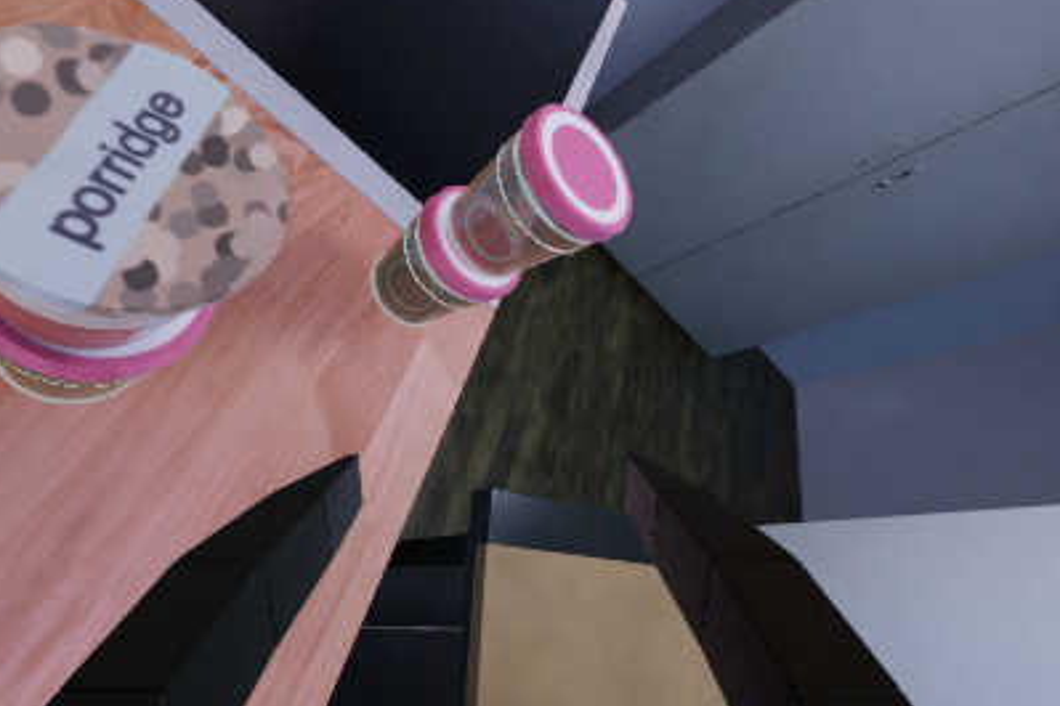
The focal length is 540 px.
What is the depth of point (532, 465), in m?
1.66
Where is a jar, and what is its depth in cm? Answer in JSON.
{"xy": [500, 229], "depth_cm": 31.0}
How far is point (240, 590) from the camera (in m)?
0.10
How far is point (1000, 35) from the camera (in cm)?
139.4
